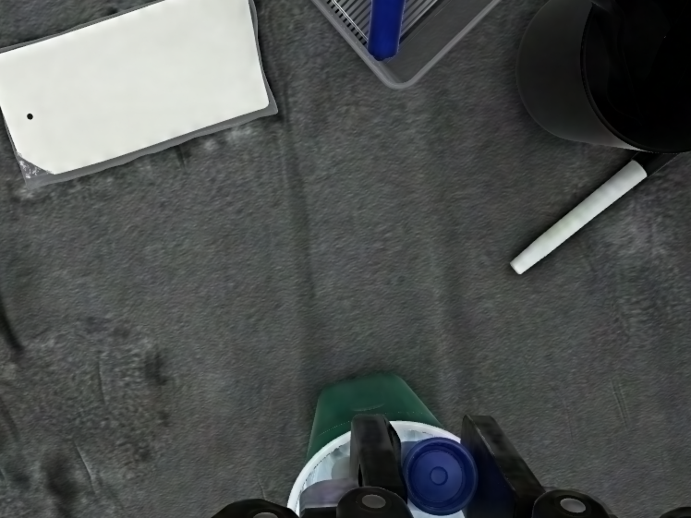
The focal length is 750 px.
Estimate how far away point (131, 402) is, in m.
0.451
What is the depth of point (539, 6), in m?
0.388
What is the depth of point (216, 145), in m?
0.410
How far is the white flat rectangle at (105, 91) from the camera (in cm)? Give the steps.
True span: about 13.8 cm
Endpoints: (4, 123), (258, 44)
Apparent span = sqrt((258 - 4)^2 + (123 - 44)^2) = 266 px
Distance from the camera = focal length * true span / apparent span = 750 * 13.8 / 266 = 38.9 cm
